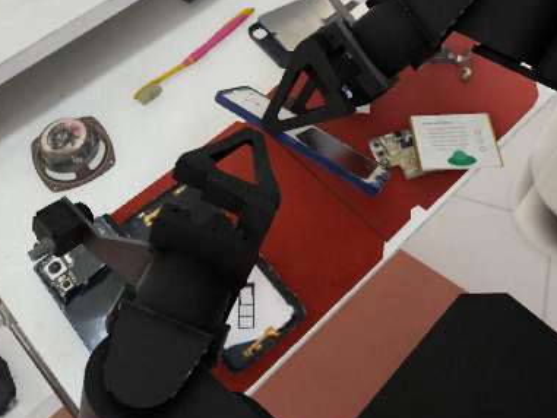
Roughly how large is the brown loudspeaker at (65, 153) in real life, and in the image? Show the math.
Actual size ≈ 7.9 cm
Edge pixels: (35, 167), (108, 135)
Size in the image = √((108 - 35)² + (167 - 135)²) = 80 px
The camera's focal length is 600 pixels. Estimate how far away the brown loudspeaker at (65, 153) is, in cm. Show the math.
Distance from the camera = focal length · actual size / size in the image = 600 · 7.9 / 80 = 59.2 cm
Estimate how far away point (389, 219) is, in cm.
57.5
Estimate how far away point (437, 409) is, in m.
1.008
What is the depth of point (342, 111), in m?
0.454
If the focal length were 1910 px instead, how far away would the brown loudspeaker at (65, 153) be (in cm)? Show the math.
Distance from the camera = focal length · actual size / size in the image = 1910 · 7.9 / 80 = 188.6 cm
